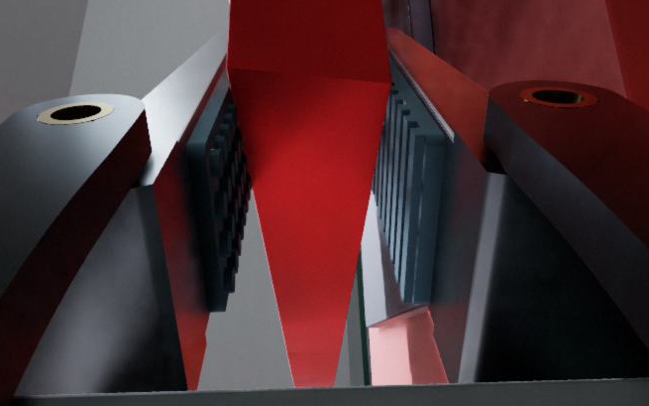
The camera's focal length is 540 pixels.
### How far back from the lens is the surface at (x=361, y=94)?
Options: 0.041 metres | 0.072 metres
0.072 metres

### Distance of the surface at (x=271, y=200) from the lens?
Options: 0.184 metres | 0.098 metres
0.098 metres

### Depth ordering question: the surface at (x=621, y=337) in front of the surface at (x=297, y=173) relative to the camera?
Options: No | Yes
Yes

